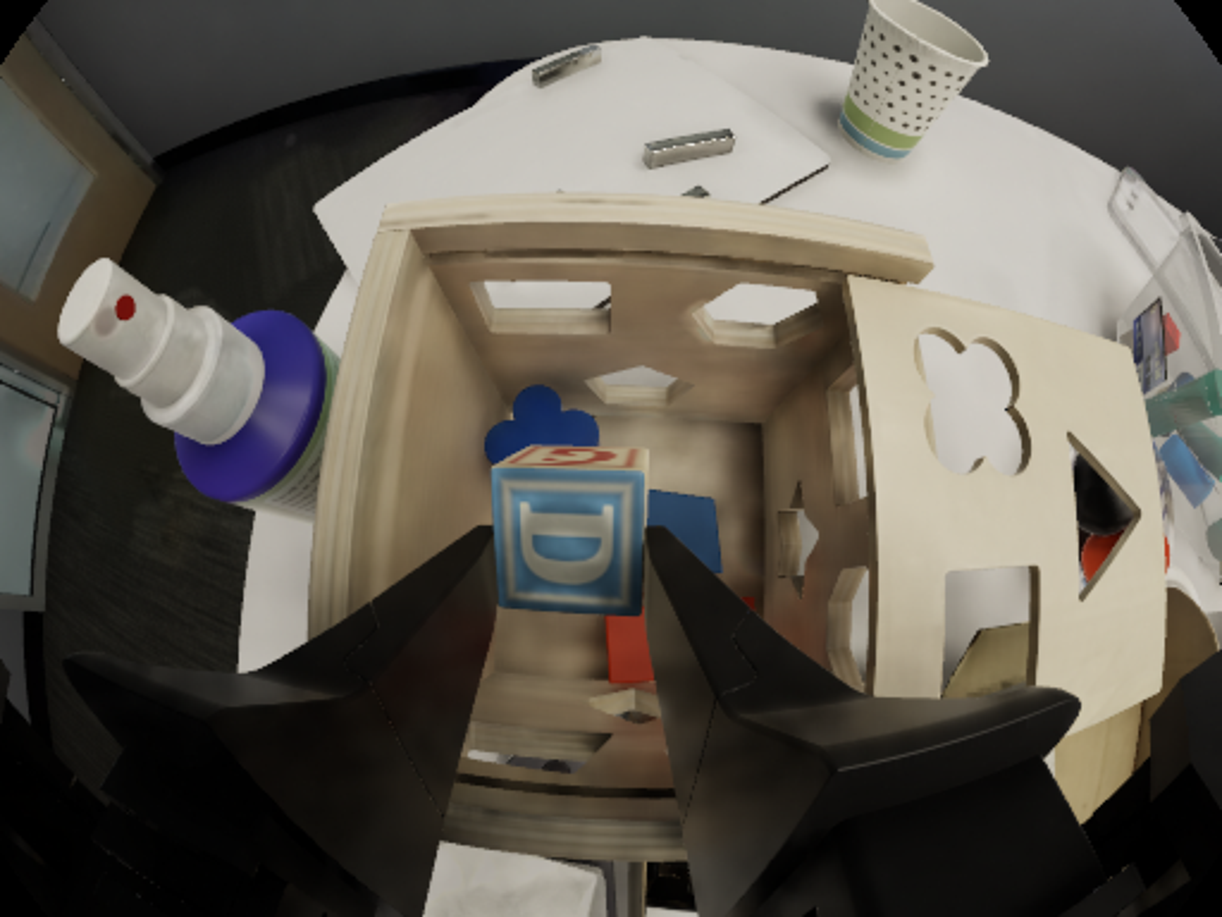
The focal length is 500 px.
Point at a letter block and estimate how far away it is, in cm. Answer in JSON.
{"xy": [562, 502], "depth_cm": 9.1}
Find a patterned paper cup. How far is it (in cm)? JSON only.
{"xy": [881, 101], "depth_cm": 24.0}
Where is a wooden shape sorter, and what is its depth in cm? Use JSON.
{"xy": [781, 385], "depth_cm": 18.8}
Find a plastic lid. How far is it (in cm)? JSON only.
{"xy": [1115, 208], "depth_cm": 29.3}
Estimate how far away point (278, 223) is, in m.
1.22
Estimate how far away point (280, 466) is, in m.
0.10
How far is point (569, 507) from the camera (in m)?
0.09
